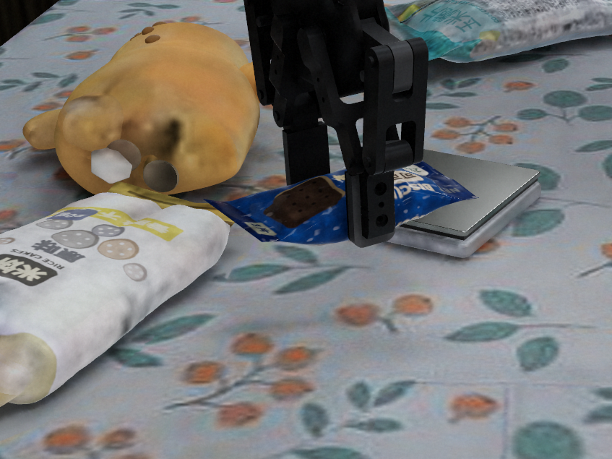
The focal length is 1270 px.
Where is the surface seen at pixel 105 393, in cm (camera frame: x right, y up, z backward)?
(-9.6, -7.8, -60.8)

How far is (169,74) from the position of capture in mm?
819

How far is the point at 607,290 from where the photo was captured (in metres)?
0.665

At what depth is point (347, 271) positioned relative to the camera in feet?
2.314

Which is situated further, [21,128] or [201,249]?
[21,128]

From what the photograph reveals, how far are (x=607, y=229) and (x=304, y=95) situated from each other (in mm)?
208

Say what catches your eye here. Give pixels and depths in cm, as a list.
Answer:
- blue cookie packet [306, 207]: 60.0 cm
- yellow-orange plush toy [177, 114]: 79.4 cm

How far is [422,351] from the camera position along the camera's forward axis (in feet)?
2.042

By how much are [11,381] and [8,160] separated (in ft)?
1.108

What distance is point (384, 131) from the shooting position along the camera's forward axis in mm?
541

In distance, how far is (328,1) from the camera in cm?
55.2

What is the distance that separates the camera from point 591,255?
70.2 cm

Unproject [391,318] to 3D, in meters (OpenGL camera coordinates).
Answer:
(0.044, -0.046, -0.654)

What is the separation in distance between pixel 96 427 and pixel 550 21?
567 millimetres

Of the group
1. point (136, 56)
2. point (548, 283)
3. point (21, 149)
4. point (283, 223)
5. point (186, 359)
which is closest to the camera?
point (283, 223)

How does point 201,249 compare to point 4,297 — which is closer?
point 4,297

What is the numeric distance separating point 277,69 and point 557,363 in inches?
7.60

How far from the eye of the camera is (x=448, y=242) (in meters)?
0.708
